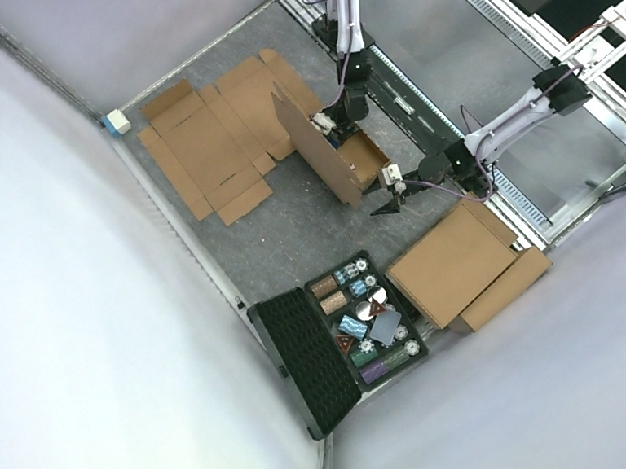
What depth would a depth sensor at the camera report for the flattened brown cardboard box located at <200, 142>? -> 124 centimetres.
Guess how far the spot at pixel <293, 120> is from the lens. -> 102 centimetres.
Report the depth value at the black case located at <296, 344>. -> 94 centimetres.
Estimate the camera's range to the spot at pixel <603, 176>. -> 115 centimetres.
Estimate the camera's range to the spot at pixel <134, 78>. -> 128 centimetres.
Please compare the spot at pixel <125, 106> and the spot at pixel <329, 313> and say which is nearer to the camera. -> The spot at pixel <329, 313>.
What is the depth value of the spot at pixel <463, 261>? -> 94 centimetres.
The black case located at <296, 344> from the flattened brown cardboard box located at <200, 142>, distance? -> 71 centimetres.
